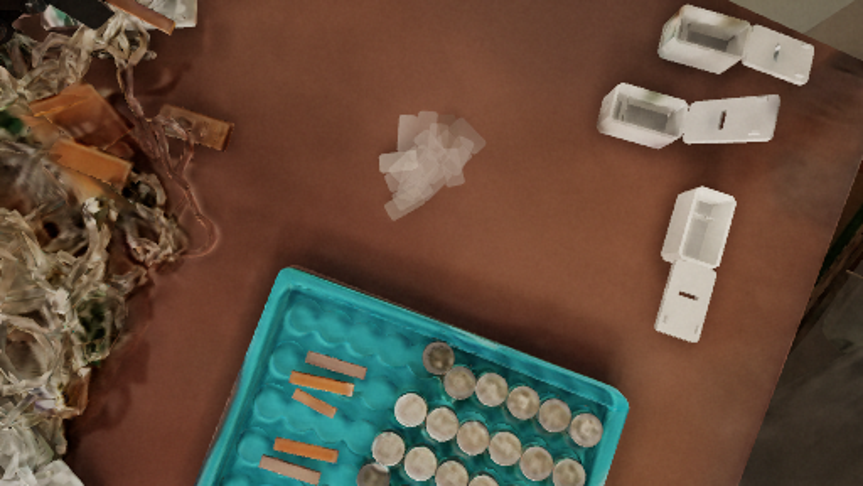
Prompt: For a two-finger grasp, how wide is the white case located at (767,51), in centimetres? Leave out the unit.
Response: 1.7

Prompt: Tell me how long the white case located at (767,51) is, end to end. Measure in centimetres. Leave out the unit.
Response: 5.5

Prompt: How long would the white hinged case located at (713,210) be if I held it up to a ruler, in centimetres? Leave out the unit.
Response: 5.4

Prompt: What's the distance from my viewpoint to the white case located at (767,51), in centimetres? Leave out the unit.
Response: 16.7

